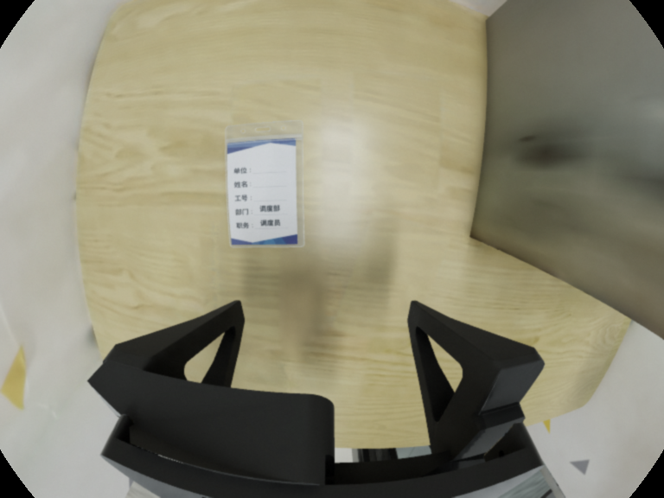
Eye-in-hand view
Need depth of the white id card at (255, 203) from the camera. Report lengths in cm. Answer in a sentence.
Along the camera's viewing axis, the white id card at (255, 203) is 24.1 cm out.

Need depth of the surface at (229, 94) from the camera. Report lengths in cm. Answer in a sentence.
Along the camera's viewing axis, the surface at (229, 94) is 21.6 cm out.

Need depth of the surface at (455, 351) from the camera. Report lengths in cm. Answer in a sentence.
Along the camera's viewing axis, the surface at (455, 351) is 8.2 cm out.

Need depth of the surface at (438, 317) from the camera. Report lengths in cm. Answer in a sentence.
Along the camera's viewing axis, the surface at (438, 317) is 10.1 cm out.

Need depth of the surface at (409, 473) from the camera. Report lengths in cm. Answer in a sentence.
Along the camera's viewing axis, the surface at (409, 473) is 6.8 cm out.

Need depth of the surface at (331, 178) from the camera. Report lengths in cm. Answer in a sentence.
Along the camera's viewing axis, the surface at (331, 178) is 23.8 cm out.

